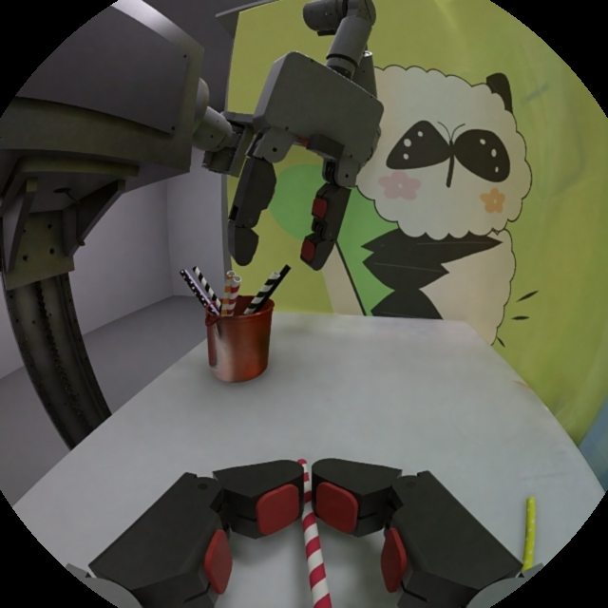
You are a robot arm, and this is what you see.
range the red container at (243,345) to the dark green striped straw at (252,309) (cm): 5.1
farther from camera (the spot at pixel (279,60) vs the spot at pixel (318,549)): spot at pixel (279,60)
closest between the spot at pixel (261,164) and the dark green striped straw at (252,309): spot at pixel (261,164)
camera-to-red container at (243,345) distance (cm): 31.7
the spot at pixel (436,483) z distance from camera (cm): 9.5
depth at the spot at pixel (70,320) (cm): 31.2
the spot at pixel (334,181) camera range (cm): 33.7
